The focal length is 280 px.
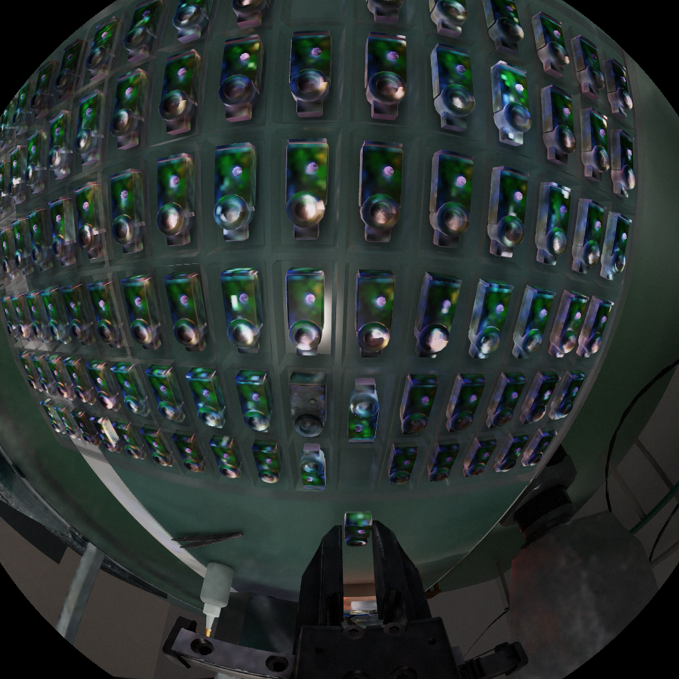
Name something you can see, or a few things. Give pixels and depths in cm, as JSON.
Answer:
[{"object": "optical module", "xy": [353, 530], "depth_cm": 11.3}, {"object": "white squeeze bottle", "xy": [215, 580], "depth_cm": 23.0}, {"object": "dark grey electronic component", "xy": [311, 386], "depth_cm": 10.8}]

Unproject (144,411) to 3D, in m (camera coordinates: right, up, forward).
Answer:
(-0.105, -0.039, 0.122)

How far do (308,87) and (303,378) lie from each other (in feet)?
0.341

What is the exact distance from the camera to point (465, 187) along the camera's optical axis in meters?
0.076

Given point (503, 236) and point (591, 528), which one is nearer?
point (503, 236)

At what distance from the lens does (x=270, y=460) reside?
0.431 feet

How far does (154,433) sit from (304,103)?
0.169m

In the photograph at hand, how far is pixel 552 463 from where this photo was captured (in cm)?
28.9

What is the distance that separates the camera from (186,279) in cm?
8.9

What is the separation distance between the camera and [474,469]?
0.451 ft

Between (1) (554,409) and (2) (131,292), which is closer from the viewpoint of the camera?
(2) (131,292)

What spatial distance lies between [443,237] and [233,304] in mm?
77

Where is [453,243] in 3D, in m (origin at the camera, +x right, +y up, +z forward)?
(0.039, 0.033, 0.086)

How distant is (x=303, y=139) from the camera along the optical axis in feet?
0.226

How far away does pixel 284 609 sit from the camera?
0.276 meters

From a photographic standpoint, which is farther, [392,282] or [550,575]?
[550,575]

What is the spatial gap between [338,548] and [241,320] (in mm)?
96

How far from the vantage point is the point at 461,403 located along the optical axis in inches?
4.56
